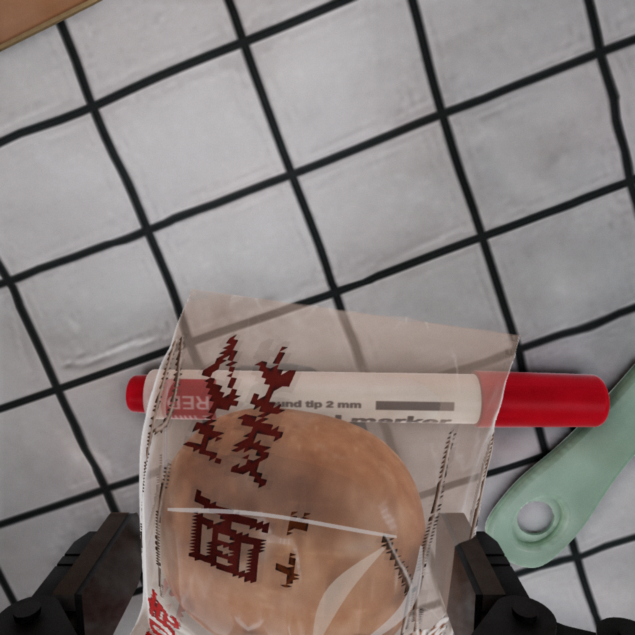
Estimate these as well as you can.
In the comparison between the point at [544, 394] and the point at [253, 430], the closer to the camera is the point at [253, 430].
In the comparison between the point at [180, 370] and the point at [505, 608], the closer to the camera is the point at [505, 608].
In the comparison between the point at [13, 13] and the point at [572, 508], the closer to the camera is the point at [13, 13].
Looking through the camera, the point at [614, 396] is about 0.168 m away.
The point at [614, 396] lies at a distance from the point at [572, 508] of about 0.039 m.
